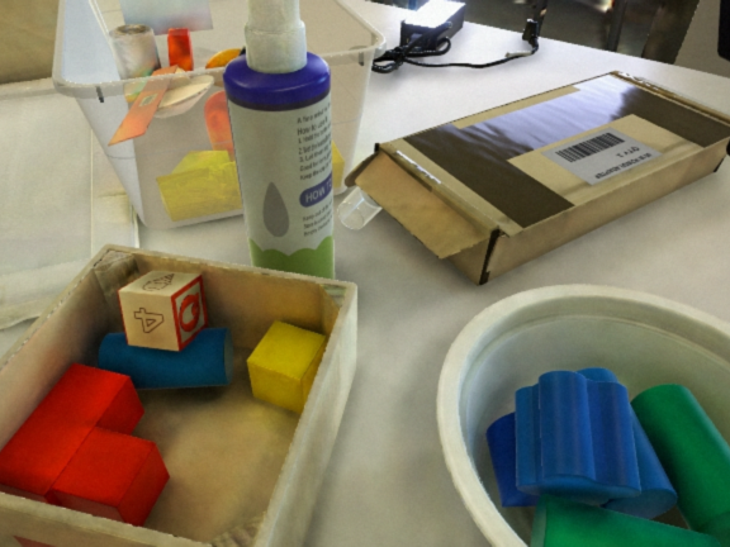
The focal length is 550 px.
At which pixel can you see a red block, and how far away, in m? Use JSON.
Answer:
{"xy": [65, 403], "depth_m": 0.241}

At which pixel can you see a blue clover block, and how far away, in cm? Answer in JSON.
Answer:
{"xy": [553, 453], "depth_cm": 19.9}

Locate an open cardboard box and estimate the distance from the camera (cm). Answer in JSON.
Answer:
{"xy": [502, 160], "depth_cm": 38.2}

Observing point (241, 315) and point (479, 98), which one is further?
point (479, 98)

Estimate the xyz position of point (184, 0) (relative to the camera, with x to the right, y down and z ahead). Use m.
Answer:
(-0.186, -0.281, 0.566)

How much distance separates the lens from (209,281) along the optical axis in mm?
275

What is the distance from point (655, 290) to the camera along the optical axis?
13.88 inches

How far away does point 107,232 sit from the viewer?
36.5cm

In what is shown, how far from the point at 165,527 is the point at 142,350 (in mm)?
81

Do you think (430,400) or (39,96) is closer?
(430,400)

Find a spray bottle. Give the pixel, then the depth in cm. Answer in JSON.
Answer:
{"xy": [281, 129], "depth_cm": 25.1}

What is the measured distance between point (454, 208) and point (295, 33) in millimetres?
148

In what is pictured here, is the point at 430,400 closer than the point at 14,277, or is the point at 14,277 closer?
the point at 430,400

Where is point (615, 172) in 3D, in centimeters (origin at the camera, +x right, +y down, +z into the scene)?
(16.9, -6.8, 37.5)

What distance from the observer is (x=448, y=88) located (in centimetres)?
57.9

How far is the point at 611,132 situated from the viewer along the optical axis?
0.417m

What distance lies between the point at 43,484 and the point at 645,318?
268mm

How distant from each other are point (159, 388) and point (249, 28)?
0.175m

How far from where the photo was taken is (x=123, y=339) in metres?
0.269

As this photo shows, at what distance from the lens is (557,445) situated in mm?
200

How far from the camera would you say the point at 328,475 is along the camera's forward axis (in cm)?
25.4
